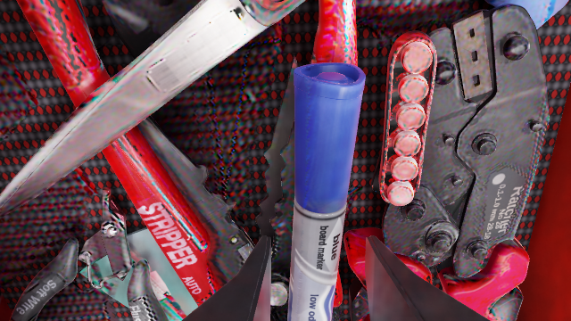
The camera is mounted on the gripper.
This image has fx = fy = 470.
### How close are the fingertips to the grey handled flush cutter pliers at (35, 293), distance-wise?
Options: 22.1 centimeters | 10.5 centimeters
10.5 centimeters

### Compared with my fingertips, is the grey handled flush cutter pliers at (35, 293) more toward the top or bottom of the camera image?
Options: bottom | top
bottom

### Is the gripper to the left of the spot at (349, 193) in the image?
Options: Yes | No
Yes

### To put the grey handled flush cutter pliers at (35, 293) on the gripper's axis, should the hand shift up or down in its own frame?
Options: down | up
down

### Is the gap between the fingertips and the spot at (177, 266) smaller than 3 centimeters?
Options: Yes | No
No

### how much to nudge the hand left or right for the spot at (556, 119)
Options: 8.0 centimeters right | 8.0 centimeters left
8.0 centimeters right

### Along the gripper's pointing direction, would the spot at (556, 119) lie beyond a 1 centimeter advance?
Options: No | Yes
Yes

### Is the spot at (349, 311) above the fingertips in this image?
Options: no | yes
no

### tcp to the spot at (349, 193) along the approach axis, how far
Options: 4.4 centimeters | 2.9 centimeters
2.9 centimeters

